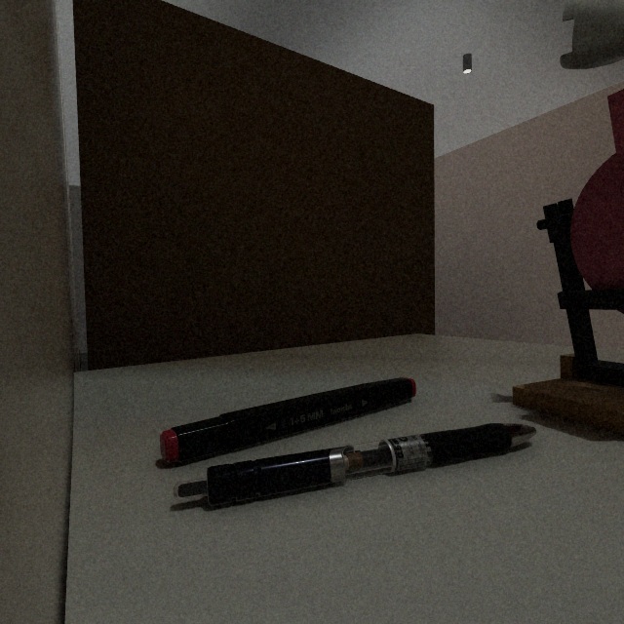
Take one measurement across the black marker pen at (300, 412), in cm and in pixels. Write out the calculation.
True span ≈ 1.7 cm
Endpoints: (296, 397), (305, 430)
Span in pixels = √((305 − 296)² + (430 − 397)²) = 34 px
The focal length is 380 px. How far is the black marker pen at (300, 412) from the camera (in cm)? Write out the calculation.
Distance from the camera = focal length × true span ÷ span in pixels = 380 × 1.7 ÷ 34 = 19.0 cm
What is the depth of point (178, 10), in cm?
58.2
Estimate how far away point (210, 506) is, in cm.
12.7
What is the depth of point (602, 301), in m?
0.205
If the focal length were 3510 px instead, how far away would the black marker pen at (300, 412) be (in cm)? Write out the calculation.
Distance from the camera = focal length × true span ÷ span in pixels = 3510 × 1.7 ÷ 34 = 175.5 cm
